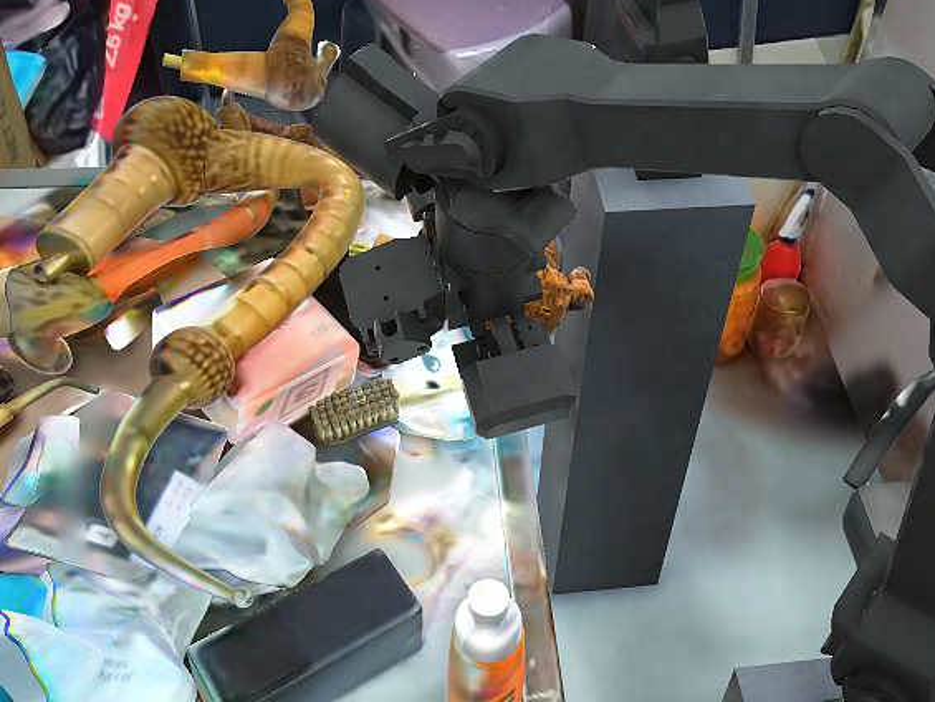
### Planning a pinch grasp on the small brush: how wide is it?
3.5 centimetres

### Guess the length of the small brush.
6.4 centimetres

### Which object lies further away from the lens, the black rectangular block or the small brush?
The small brush

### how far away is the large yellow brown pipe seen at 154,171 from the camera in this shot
92.7 centimetres

